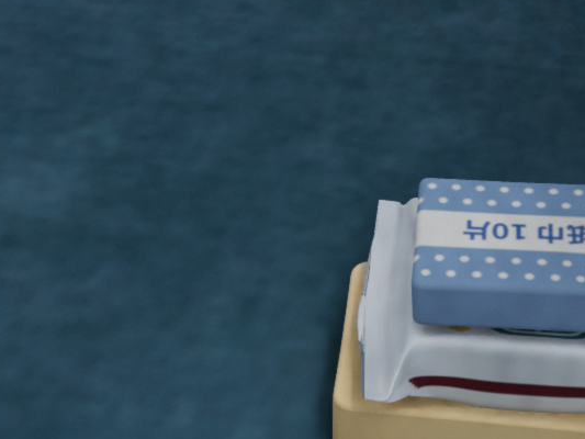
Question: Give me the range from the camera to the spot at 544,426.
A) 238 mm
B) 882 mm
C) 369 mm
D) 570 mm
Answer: D

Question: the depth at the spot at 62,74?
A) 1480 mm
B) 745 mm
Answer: B

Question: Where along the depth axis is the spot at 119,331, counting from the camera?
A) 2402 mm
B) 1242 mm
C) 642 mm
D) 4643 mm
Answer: C

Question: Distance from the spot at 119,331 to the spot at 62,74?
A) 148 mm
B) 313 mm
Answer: A

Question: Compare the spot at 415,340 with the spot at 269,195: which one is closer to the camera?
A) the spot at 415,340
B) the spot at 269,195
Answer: A

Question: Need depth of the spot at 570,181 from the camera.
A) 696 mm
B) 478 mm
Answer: A

